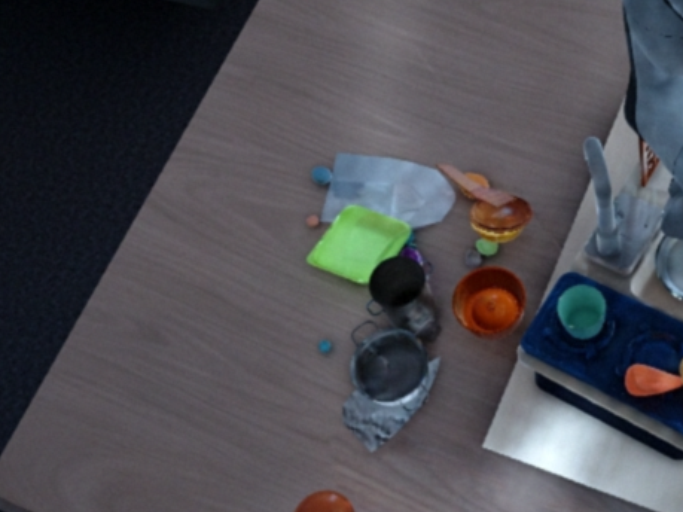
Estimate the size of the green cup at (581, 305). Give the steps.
Physical size: about 6.1 cm
Edge pixels: (581, 284), (581, 339)
Size in pixels = 339 - 284 = 55 px
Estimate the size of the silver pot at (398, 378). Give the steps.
Physical size: about 10.2 cm
Edge pixels: (389, 328), (389, 405)
Size in pixels = 405 - 328 = 77 px
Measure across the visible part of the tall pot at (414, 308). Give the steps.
Physical size: about 8.1 cm
Edge pixels: (369, 290), (432, 297)
Size in pixels = sqrt((432 - 369)^2 + (297 - 290)^2) = 63 px
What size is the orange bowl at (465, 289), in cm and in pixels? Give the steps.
Physical size: about 9.6 cm
Edge pixels: (488, 266), (488, 339)
Size in pixels = 339 - 266 = 73 px
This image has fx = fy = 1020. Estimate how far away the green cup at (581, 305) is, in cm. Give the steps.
Depth = focal length * physical size / size in pixels = 1020 * 6.1 / 55 = 113.1 cm
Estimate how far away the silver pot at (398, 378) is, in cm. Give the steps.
Depth = focal length * physical size / size in pixels = 1020 * 10.2 / 77 = 135.1 cm
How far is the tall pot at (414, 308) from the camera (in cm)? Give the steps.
Depth = focal length * physical size / size in pixels = 1020 * 8.1 / 63 = 131.1 cm
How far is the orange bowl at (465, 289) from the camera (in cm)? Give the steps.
Depth = focal length * physical size / size in pixels = 1020 * 9.6 / 73 = 134.1 cm
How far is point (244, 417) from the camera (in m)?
1.33
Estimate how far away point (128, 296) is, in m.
1.44
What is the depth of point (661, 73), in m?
0.96
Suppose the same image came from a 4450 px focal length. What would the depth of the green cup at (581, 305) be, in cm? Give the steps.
Depth = focal length * physical size / size in pixels = 4450 * 6.1 / 55 = 493.5 cm
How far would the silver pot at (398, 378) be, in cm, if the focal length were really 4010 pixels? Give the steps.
Depth = focal length * physical size / size in pixels = 4010 * 10.2 / 77 = 531.2 cm
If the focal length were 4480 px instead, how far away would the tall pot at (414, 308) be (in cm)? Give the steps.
Depth = focal length * physical size / size in pixels = 4480 * 8.1 / 63 = 576.0 cm
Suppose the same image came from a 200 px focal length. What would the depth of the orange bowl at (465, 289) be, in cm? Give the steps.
Depth = focal length * physical size / size in pixels = 200 * 9.6 / 73 = 26.3 cm
